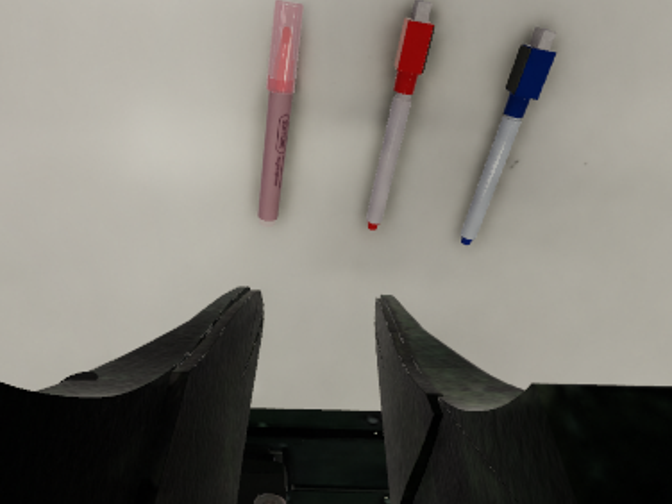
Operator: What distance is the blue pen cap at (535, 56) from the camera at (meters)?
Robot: Approx. 0.207 meters.
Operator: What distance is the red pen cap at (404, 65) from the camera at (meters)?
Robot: Approx. 0.209 meters.
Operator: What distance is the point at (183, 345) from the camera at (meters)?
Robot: Approx. 0.095 meters.
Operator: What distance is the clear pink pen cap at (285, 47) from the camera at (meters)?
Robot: Approx. 0.204 meters.
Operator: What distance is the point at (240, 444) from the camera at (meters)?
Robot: Approx. 0.124 meters.
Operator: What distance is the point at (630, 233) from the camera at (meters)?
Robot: Approx. 0.271 meters.
